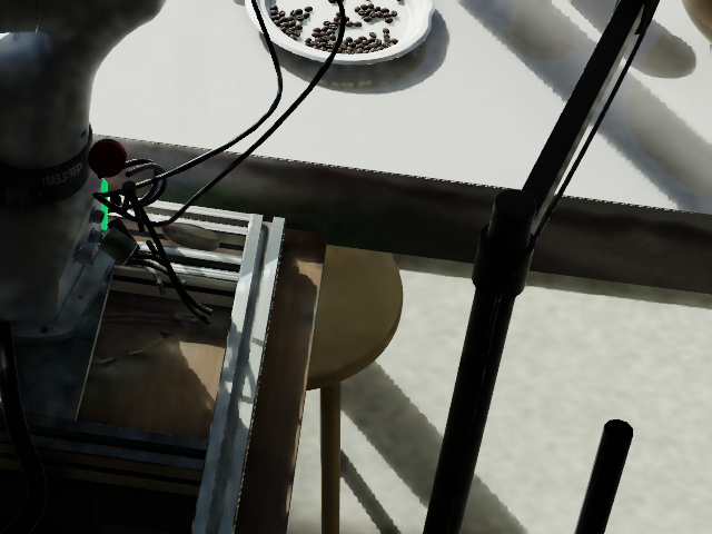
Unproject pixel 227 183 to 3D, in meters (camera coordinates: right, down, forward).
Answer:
(-0.140, -0.091, 2.263)

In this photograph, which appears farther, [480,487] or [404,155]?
[480,487]

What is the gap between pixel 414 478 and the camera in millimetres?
3016

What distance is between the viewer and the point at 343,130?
2.28m

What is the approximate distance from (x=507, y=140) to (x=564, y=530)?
868mm

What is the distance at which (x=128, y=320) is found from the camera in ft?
6.98

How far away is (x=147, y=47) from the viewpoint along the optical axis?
2340 millimetres

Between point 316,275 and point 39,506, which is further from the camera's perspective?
point 316,275

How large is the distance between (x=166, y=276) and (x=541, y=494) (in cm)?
105.6

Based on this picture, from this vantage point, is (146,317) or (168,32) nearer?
(146,317)

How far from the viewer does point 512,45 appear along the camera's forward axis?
241.6 centimetres

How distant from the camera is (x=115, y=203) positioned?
2067 mm

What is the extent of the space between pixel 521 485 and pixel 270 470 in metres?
1.08

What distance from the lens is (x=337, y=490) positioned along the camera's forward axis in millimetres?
2754

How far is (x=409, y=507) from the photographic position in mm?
2978

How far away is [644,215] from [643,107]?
16.7 centimetres

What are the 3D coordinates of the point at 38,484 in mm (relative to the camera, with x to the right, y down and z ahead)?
(-293, 201, 1917)
